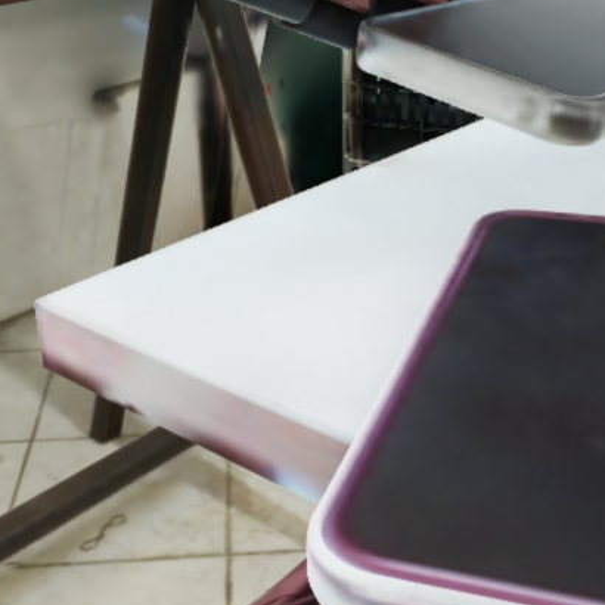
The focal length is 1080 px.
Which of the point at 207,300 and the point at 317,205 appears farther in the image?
the point at 317,205

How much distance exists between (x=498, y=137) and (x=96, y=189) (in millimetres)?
1884

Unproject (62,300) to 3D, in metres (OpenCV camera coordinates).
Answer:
(-0.059, -0.001, 0.267)

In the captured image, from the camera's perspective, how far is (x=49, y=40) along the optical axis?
2.011 m

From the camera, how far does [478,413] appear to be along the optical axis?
0.194 metres

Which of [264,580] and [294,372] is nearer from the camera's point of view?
[294,372]

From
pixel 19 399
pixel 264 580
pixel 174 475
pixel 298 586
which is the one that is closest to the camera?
pixel 298 586

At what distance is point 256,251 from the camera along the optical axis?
0.958ft

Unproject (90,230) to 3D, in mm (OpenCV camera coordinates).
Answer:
(-433, -147, 2209)

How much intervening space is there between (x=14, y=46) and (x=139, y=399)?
1840 millimetres

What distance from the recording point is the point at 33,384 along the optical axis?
6.120 ft

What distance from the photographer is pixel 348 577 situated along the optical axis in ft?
0.509

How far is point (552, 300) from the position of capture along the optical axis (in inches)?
9.23

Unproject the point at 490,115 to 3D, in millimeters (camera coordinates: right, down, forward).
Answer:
(50, -49, 286)

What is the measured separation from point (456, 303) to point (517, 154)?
143 mm

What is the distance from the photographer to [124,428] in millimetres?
1727

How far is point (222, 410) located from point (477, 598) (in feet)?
0.301

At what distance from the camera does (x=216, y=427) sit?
233 millimetres

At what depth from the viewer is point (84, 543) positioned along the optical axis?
4.804 feet

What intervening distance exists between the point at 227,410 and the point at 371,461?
0.054 metres

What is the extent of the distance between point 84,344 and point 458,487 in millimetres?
115

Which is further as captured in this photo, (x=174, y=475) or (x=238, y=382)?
(x=174, y=475)

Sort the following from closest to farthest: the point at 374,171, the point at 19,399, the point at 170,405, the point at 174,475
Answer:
the point at 170,405, the point at 374,171, the point at 174,475, the point at 19,399
